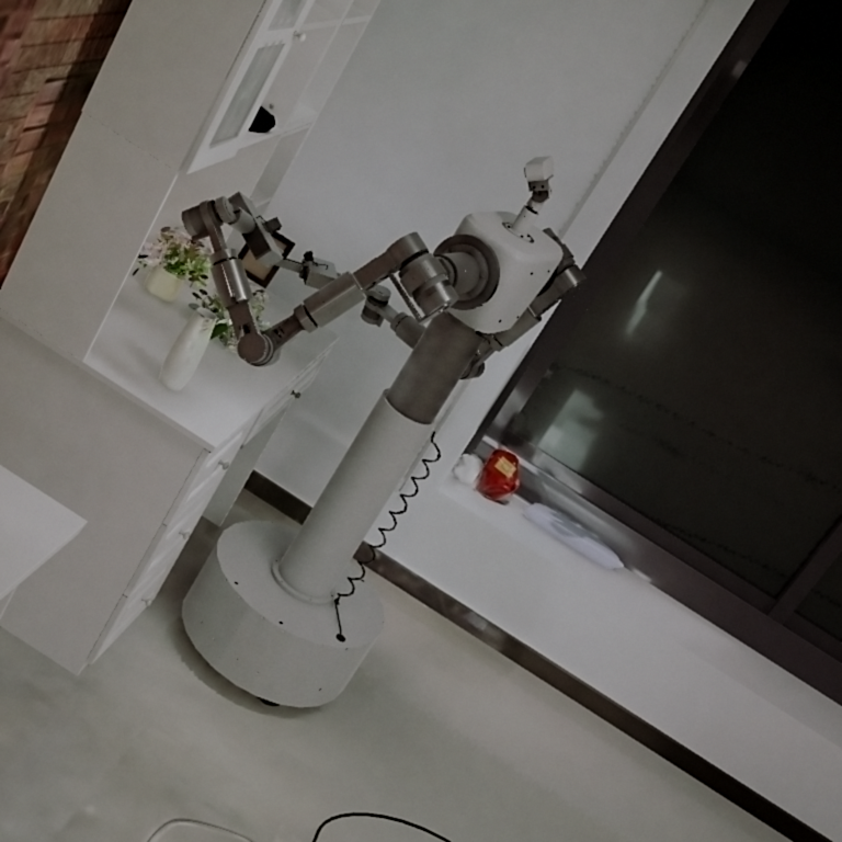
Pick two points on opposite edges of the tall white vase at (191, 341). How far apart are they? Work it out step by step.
Actual size ≈ 21.0 cm
Edges: (168, 389), (208, 309)
Size in pixels = √((208 - 168)² + (389 - 309)²) = 89 px
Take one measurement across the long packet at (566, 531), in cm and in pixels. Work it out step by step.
Actual size ≈ 37.3 cm
Edges: (528, 506), (622, 567)
Size in pixels = √((622 - 528)² + (567 - 506)²) = 112 px
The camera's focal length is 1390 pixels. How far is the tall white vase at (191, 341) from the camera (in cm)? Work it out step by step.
Depth = focal length × actual size / size in pixels = 1390 × 21.0 / 89 = 328.0 cm
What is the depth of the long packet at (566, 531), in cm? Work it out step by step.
Depth = focal length × actual size / size in pixels = 1390 × 37.3 / 112 = 462.9 cm
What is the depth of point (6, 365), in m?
3.221
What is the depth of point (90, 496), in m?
3.278
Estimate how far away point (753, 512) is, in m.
4.637
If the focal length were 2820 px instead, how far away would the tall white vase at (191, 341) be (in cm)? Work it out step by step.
Depth = focal length × actual size / size in pixels = 2820 × 21.0 / 89 = 665.4 cm
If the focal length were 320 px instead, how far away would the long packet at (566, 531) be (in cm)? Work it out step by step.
Depth = focal length × actual size / size in pixels = 320 × 37.3 / 112 = 106.6 cm
